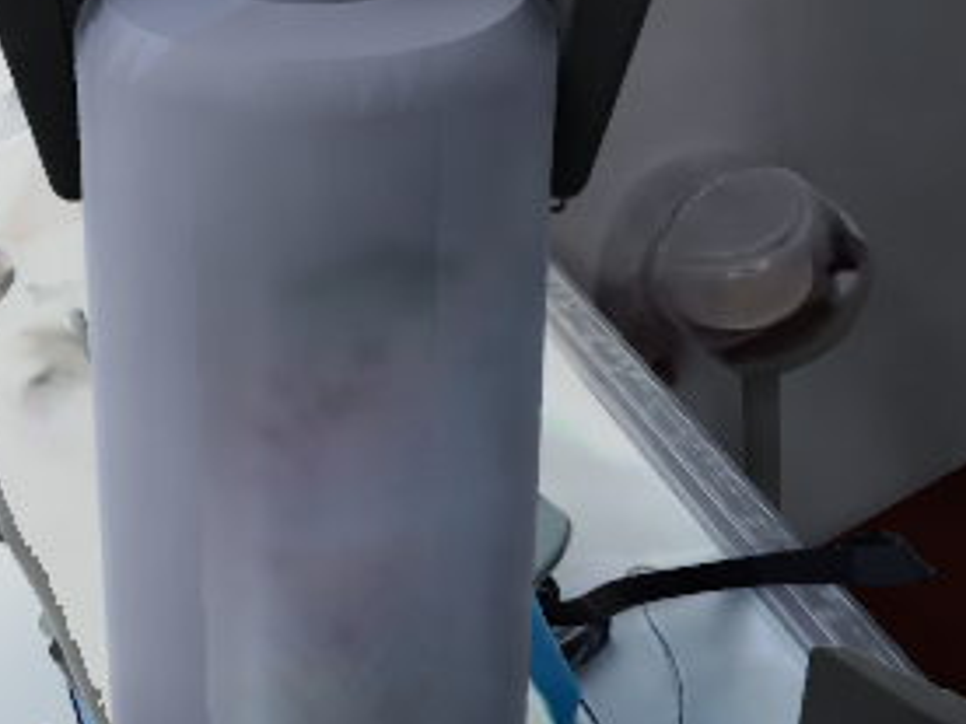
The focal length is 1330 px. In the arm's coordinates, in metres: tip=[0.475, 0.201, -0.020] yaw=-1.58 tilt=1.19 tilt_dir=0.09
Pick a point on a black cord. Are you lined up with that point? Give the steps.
Black cord: pixel (841, 564)
Where the gripper would land if it went straight down: below the image
Error right in the image ≈ 0.121 m
Error up in the image ≈ 0.233 m
Image right, in the arm's axes = (cos(yaw), sin(yaw)) = (cos(-1.58), sin(-1.58)) = (-0.009, -1.000)
Image up, in the arm's axes = (-sin(yaw), cos(yaw)) = (1.000, -0.009)
Move = error right × image right + error up × image up = 0.121 × (-0.009, -1.000) + 0.233 × (1.000, -0.009) = (0.232, -0.123) m
New position = tip + move = (0.475, 0.201) + (0.232, -0.123) = (0.707, 0.078) m
Length of the move = √(0.232² + (-0.123)²) = 0.263 m
Lined up (within 0.02 m)? 0.263 ≥ 0.02, so no
